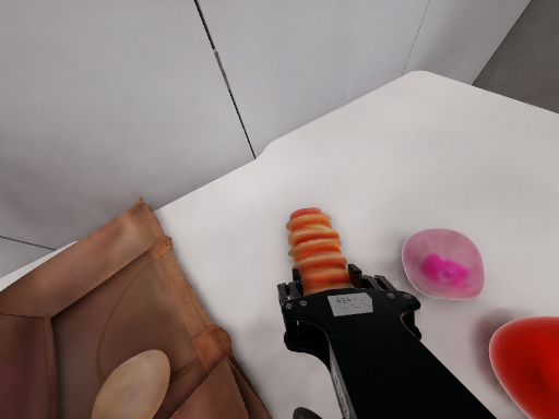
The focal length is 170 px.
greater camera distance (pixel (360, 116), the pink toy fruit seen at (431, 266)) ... pixel (360, 116)
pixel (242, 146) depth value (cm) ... 33.2
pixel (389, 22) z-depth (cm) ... 29.0
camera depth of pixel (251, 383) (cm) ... 16.7
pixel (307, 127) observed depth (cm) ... 35.8
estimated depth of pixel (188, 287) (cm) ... 21.6
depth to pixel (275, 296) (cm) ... 20.5
